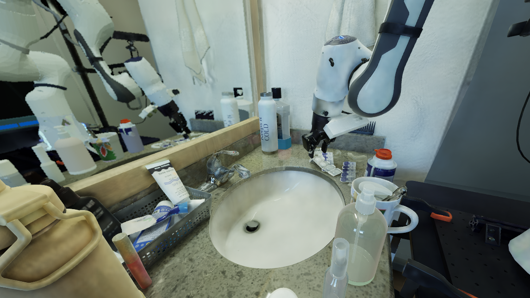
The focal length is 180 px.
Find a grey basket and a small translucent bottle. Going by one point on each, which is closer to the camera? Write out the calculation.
Grey basket: at (176, 226), depth ≈ 36.9 cm
Small translucent bottle: at (338, 289), depth ≈ 24.1 cm
Depths: 24.1 < 36.9
Closer: small translucent bottle
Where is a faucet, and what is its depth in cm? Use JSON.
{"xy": [212, 164], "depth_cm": 56.2}
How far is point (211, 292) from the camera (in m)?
0.305
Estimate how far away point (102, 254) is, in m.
0.188
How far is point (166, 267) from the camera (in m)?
0.346
